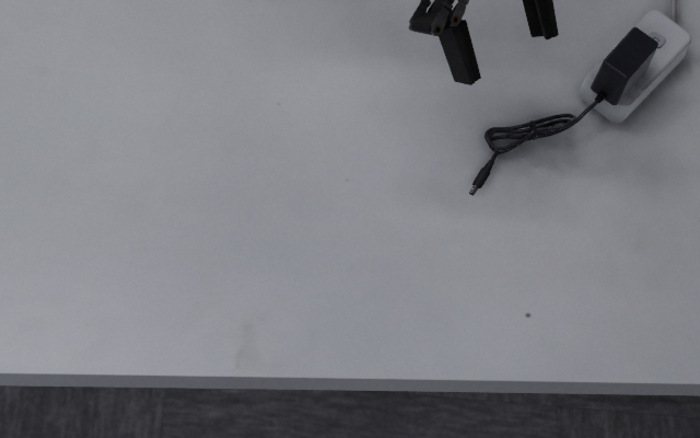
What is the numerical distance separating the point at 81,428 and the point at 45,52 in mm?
743

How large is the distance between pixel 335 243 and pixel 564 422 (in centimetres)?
86.1

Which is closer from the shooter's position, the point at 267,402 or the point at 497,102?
the point at 497,102

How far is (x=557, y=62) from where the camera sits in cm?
194.9

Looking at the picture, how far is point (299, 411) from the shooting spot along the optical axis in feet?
8.339

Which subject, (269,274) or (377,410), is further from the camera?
(377,410)

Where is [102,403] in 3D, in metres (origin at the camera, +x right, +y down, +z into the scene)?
(-0.305, 0.227, 2.507)

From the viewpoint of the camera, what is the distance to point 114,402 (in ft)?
8.234

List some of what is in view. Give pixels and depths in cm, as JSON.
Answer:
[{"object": "black power adapter cable", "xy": [489, 139], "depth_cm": 187.9}]

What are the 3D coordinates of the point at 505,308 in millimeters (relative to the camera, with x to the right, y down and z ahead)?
(138, 79, 1807)

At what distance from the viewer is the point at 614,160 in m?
1.903

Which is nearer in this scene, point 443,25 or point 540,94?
point 443,25

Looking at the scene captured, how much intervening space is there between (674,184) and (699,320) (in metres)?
0.142

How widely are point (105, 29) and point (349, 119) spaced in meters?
0.242

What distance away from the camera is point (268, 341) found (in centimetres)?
175.6

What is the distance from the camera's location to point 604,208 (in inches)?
73.82

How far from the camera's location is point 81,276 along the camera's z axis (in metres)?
1.759

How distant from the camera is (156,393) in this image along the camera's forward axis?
252.4cm
